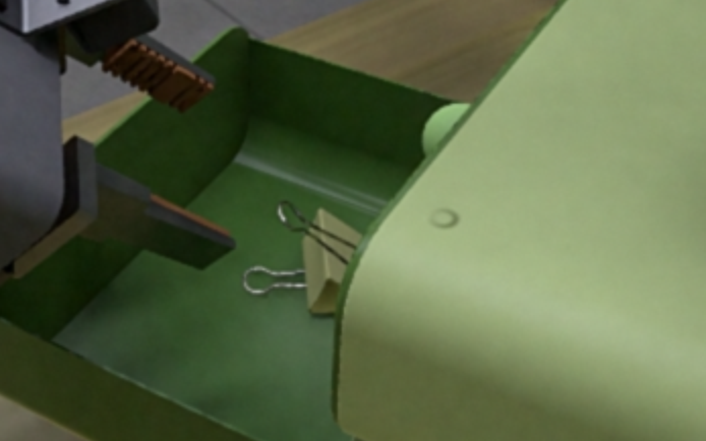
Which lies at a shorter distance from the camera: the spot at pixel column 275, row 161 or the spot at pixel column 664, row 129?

The spot at pixel column 664, row 129 is closest.

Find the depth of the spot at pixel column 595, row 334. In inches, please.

About 10.9 in.

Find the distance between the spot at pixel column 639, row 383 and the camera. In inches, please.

The spot at pixel column 639, row 383 sits about 10.7 in away.

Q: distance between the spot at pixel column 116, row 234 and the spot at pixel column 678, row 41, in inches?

About 6.8 in, straight-line.

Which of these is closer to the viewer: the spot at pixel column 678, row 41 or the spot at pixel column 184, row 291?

That would be the spot at pixel column 678, row 41.

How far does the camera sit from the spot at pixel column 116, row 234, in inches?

Around 14.2 in.

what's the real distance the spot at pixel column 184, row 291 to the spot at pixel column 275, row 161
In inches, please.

My estimate is 3.5 in.

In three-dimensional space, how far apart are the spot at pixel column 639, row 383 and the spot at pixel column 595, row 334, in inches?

0.6 in or so.

